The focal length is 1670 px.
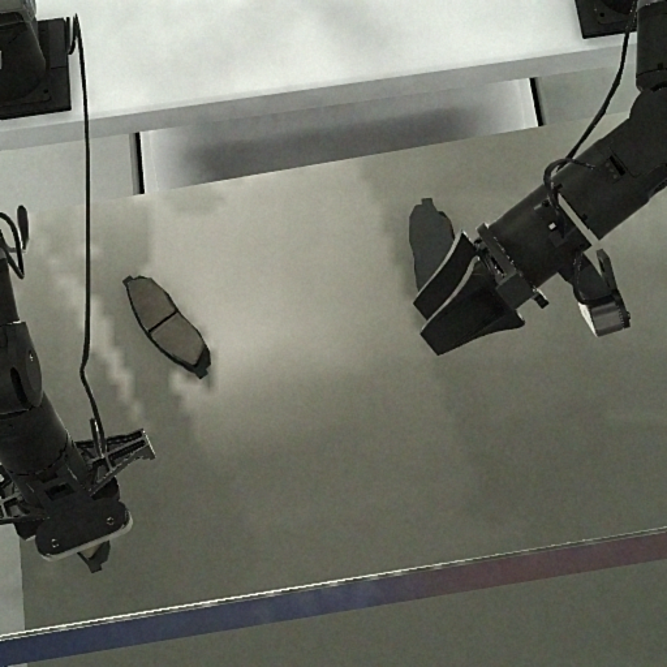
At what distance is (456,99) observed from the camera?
1.789 m

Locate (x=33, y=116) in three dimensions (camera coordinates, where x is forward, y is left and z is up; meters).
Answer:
(1.617, 0.292, 0.211)

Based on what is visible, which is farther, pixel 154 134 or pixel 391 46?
pixel 154 134

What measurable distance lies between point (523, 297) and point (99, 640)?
0.426 m

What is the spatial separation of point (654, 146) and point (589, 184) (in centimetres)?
5.1

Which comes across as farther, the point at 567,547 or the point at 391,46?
the point at 391,46

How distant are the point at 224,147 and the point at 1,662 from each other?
3.493 feet

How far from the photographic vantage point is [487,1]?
5.343ft

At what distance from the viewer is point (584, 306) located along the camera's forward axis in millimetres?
1204

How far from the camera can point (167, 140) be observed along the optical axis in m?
1.854

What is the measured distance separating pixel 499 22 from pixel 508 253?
51.6 cm

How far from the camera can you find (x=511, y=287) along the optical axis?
1.116 meters

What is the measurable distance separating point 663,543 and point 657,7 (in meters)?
0.490

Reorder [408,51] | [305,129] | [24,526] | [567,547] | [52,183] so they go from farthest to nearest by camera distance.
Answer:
[52,183]
[305,129]
[408,51]
[24,526]
[567,547]

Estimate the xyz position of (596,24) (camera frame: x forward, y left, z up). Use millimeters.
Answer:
(1600, -252, 297)

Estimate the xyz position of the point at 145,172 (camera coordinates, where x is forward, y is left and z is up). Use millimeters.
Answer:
(2130, 241, 206)

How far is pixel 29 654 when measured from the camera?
0.818 meters

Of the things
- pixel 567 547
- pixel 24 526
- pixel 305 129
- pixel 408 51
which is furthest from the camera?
pixel 305 129

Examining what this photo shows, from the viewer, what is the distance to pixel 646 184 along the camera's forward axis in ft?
3.794

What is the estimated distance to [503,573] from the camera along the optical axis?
0.809 m

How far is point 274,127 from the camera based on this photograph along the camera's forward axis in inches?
70.72

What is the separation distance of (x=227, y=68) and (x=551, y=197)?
58.6cm

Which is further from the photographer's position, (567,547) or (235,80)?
(235,80)
